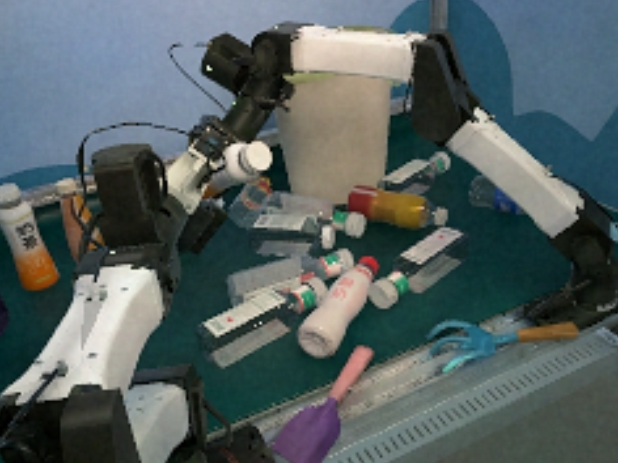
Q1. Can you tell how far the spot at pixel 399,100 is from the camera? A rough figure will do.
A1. 55in.

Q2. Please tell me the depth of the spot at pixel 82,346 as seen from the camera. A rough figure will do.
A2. 14in.

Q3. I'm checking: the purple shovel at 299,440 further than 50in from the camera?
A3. No.

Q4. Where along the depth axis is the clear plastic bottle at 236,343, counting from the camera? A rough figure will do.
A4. 30in.

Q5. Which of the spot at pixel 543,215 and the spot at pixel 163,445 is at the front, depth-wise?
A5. The spot at pixel 163,445.

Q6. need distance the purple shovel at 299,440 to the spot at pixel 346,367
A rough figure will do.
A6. 5in.

